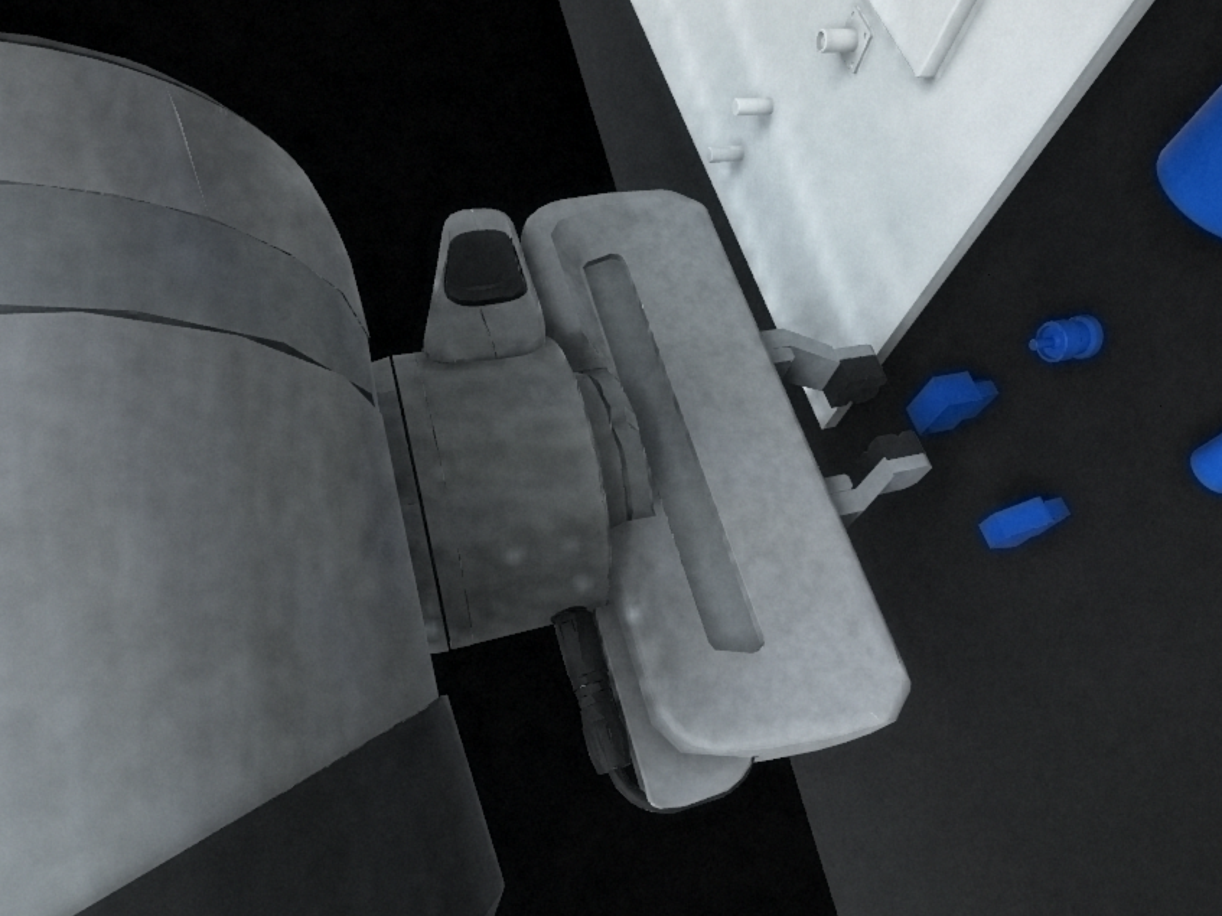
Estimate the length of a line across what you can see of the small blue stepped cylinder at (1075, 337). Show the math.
True size: about 2.3 cm
Endpoints: (1030, 348), (1102, 332)
Size in pixels = sqrt((1102 - 1030)^2 + (348 - 332)^2) = 74 px
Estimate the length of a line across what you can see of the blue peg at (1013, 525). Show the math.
True size: about 2.9 cm
Endpoints: (986, 539), (1063, 500)
Size in pixels = sqrt((1063 - 986)^2 + (539 - 500)^2) = 86 px
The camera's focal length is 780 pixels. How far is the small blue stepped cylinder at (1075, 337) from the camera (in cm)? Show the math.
Depth = focal length * true size / size in pixels = 780 * 2.3 / 74 = 24.2 cm
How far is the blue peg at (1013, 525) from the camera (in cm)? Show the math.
Depth = focal length * true size / size in pixels = 780 * 2.9 / 86 = 26.3 cm
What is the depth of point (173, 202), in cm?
11.2
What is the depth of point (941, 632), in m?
0.350
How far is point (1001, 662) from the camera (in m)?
0.316
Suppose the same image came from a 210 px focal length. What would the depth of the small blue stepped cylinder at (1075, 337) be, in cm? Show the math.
Depth = focal length * true size / size in pixels = 210 * 2.3 / 74 = 6.5 cm
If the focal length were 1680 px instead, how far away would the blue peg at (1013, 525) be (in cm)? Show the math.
Depth = focal length * true size / size in pixels = 1680 * 2.9 / 86 = 56.7 cm
